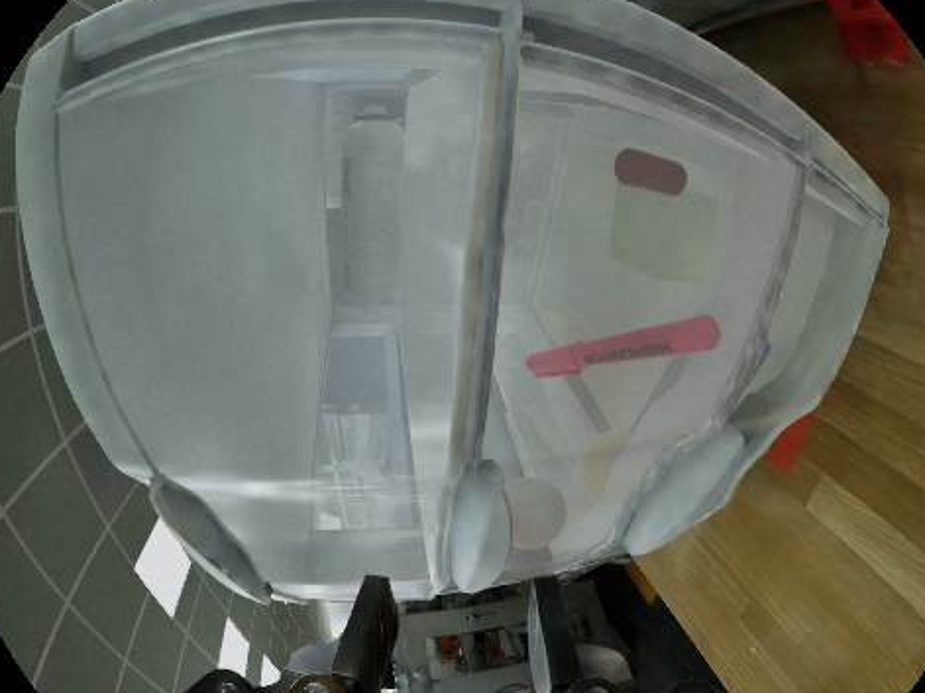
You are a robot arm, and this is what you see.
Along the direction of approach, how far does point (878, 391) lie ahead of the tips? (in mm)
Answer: roughly 26 mm
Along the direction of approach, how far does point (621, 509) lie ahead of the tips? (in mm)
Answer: roughly 48 mm
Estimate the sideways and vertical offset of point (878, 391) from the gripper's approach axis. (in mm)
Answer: right: 213 mm, up: 52 mm
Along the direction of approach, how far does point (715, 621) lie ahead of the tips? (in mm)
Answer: roughly 89 mm
